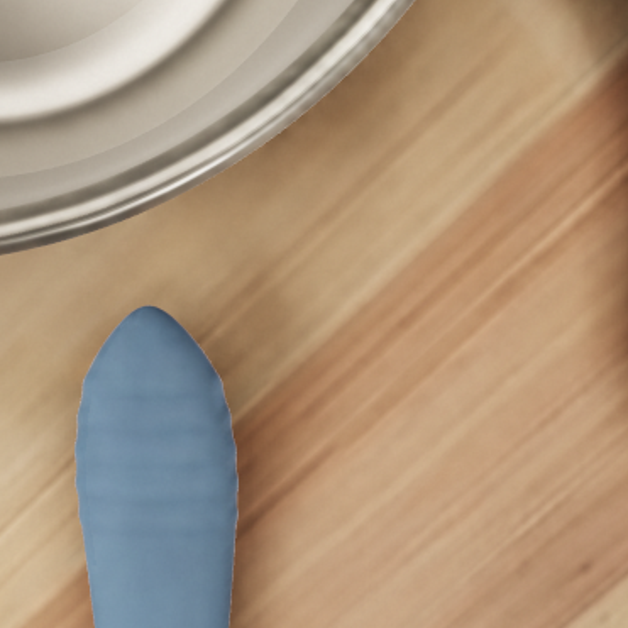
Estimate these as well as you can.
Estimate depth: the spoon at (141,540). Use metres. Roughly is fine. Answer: 0.12 m
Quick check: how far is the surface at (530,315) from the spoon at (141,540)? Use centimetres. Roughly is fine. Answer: 6 cm
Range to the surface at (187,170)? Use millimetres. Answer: 82 mm
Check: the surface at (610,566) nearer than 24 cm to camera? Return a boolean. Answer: True
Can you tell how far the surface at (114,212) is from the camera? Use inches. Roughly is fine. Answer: 3 in
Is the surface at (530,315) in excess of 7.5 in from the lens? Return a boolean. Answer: False
